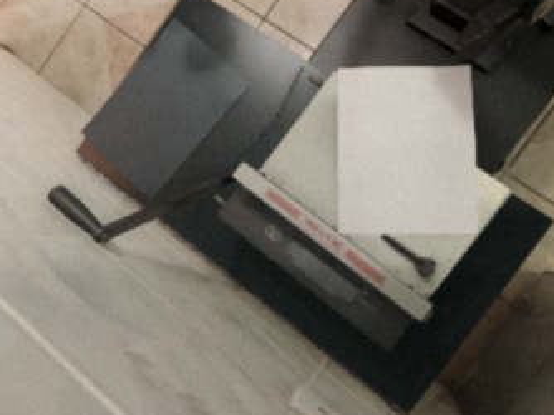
**Question:** Compare the depth of pixel (360, 288) and the dark grey cover sheet at (136, 135); which is closer to the camera?
**Answer:** pixel (360, 288)

**Question:** Taking depth into account, what's the distance between the dark grey cover sheet at (136, 135) and the white paper sheet at (433, 150)? Measure in centimetres. Number only.
**Answer:** 57.1

**Question:** Say the depth of pixel (174, 130). Measure in centimetres. Number only.
**Answer:** 107.0

**Question:** How far from the white wall switch at (311, 395) is pixel (360, 288)? Measure in centimetres. Number only.
**Answer:** 21.2

**Question:** Give me the depth of the white paper sheet at (433, 150). Measure in centimetres. Number only.
**Answer:** 87.6

